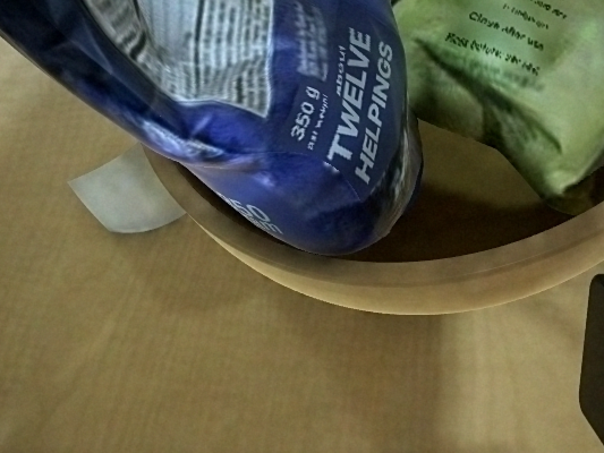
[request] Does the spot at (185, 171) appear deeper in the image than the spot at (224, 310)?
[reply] no
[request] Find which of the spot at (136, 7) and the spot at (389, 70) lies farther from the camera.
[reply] the spot at (389, 70)
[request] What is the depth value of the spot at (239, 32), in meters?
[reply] 0.281 meters
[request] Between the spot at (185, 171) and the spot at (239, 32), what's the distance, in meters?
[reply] 0.118 meters
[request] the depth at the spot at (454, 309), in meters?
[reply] 0.343 meters
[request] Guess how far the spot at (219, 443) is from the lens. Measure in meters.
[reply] 0.436 meters
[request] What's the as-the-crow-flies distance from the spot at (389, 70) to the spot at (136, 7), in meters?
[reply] 0.102 meters
